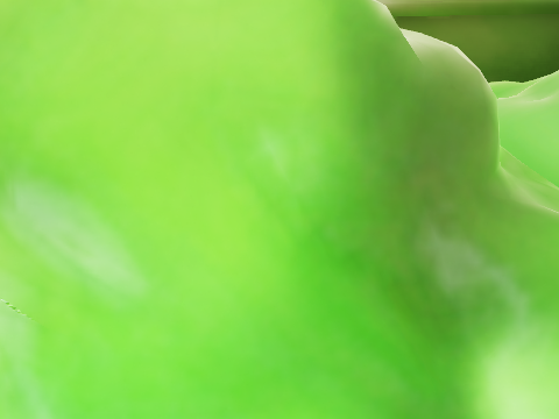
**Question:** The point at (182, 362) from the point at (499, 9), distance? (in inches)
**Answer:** About 5.4 inches apart.

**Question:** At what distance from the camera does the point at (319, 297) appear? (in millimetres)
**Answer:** Maybe 113 millimetres.

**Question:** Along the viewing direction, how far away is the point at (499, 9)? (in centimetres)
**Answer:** It's roughly 20.9 centimetres from the lens.

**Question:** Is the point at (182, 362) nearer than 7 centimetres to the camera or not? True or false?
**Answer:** false

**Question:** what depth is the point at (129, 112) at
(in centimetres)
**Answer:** It's roughly 10.4 centimetres from the lens.

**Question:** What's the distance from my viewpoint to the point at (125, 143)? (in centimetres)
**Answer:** 10.3 centimetres or so.

